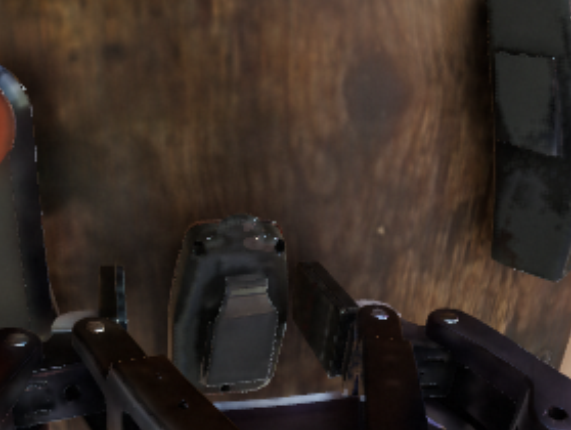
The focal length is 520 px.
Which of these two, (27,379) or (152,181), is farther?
(152,181)

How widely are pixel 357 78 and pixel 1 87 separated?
10.9 centimetres

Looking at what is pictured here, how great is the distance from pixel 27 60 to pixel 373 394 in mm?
126

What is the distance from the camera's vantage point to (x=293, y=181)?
169mm

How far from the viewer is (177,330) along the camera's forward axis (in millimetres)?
147

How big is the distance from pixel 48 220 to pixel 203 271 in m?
0.053

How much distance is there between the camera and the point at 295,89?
0.525 feet

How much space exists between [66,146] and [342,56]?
0.092m

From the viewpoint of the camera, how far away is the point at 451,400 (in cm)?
12.9

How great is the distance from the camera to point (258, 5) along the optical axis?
0.487 ft

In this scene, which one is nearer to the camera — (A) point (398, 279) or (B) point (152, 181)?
(B) point (152, 181)

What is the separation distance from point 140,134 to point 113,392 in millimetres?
85

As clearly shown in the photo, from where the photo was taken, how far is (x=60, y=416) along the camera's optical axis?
0.103 metres

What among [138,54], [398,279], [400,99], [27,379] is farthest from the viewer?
[398,279]

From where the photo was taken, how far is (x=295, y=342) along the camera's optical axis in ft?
0.623

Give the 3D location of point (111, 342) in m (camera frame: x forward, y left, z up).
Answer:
(0.104, 0.036, -0.028)

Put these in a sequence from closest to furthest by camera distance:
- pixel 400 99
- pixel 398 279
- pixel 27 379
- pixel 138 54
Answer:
pixel 27 379 → pixel 138 54 → pixel 400 99 → pixel 398 279

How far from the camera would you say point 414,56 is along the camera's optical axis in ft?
0.557

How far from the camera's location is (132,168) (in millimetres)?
152

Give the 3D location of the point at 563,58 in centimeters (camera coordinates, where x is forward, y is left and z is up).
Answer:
(15.0, -9.4, 4.8)

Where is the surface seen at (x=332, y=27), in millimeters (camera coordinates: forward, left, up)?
(158, -17, 59)

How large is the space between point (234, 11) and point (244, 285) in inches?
3.16
